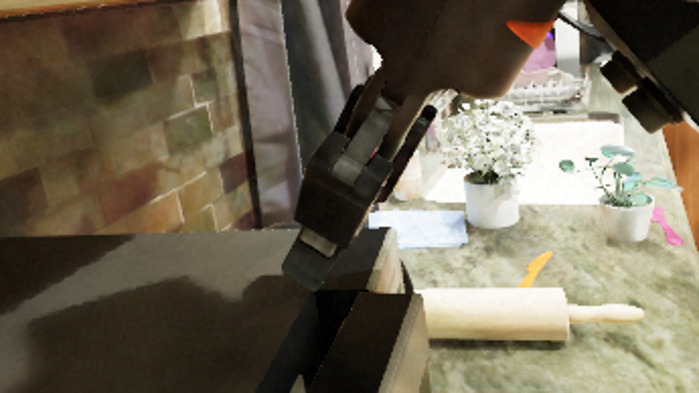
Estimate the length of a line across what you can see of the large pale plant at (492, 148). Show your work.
Physical size ~ 24.0 cm
Opposite edges: (477, 226), (502, 101)
Size in pixels = sqrt((502 - 477)**2 + (226 - 101)**2) = 127 px
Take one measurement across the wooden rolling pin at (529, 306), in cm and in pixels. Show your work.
Physical size ~ 6.3 cm
Opposite edges: (529, 287), (529, 339)
Size in pixels = 339 - 287 = 52 px
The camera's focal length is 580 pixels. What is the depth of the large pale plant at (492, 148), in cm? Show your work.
Distance from the camera = focal length * physical size / size in pixels = 580 * 24.0 / 127 = 109.6 cm
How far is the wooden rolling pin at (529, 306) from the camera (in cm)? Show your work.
Distance from the camera = focal length * physical size / size in pixels = 580 * 6.3 / 52 = 70.3 cm
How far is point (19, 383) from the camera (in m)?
0.282
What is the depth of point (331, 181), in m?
0.207
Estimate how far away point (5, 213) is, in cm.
58.6
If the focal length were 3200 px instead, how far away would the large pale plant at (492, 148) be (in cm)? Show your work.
Distance from the camera = focal length * physical size / size in pixels = 3200 * 24.0 / 127 = 604.7 cm
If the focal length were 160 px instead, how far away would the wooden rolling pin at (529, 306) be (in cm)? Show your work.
Distance from the camera = focal length * physical size / size in pixels = 160 * 6.3 / 52 = 19.4 cm
